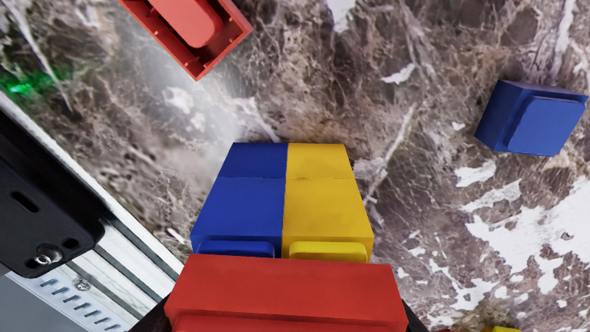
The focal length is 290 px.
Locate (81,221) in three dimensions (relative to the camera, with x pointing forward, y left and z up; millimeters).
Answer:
(174, 128, -33)

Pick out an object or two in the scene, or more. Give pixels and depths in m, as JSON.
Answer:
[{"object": "blue toy brick", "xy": [507, 110], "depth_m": 0.141}, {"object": "yellow toy brick", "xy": [303, 157], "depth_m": 0.152}]

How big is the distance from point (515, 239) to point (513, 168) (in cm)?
6.0

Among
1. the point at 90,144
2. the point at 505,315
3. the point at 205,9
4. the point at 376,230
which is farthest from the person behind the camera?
the point at 505,315

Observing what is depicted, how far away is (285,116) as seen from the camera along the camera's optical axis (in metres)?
0.16

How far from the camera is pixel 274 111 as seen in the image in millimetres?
159

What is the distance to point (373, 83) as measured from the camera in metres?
0.15

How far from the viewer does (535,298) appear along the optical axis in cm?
23.0

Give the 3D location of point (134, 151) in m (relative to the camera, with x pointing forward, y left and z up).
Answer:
(0.172, 0.094, 0.009)

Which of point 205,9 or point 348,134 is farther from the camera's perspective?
point 348,134

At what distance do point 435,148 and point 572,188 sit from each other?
95mm

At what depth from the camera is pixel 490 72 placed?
0.485 ft

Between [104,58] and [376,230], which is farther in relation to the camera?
[376,230]

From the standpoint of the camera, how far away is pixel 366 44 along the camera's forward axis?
14.2 cm

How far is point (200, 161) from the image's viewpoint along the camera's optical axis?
174 mm

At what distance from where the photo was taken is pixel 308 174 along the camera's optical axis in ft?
0.45

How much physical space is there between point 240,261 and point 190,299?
0.02 meters

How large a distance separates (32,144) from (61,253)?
2.72 inches
